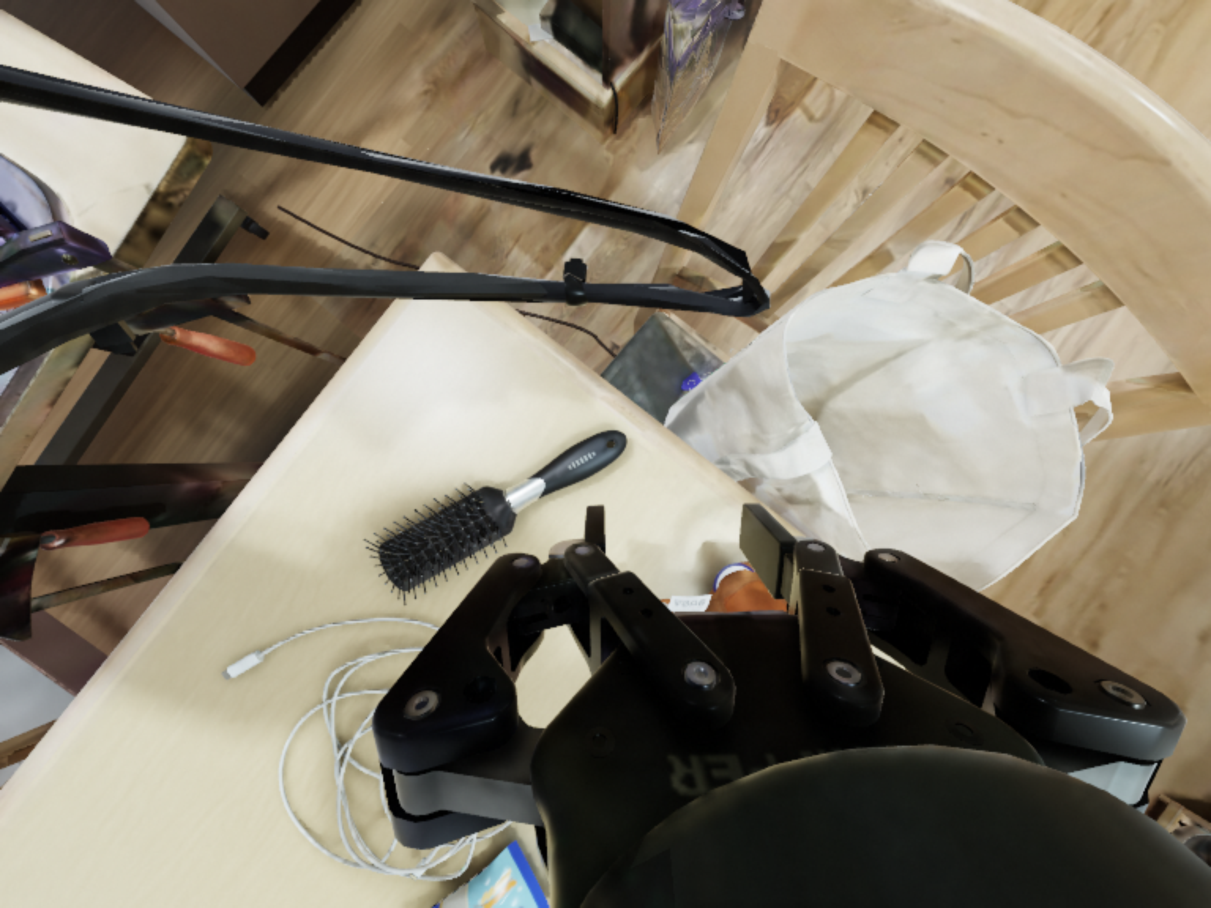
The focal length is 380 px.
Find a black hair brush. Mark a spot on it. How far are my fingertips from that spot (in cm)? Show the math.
Where the fingertips would meet: at (671, 522), depth ≈ 17.0 cm
Black hair brush: at (437, 544), depth ≈ 31.3 cm
Ahead = object depth - fingertip depth = 31.3 - 17.0 = 14.3 cm
Right of the fingertips ≈ -16.6 cm
Down from the fingertips ≈ 4.5 cm
Total distance = √(ahead² + right² + down²) = √(14.3² + (-16.6)² + 4.5²) = 22.4 cm
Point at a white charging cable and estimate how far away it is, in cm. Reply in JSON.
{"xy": [237, 669], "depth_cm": 31.7}
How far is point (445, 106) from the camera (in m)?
1.098
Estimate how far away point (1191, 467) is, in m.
1.129
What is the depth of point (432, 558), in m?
0.313
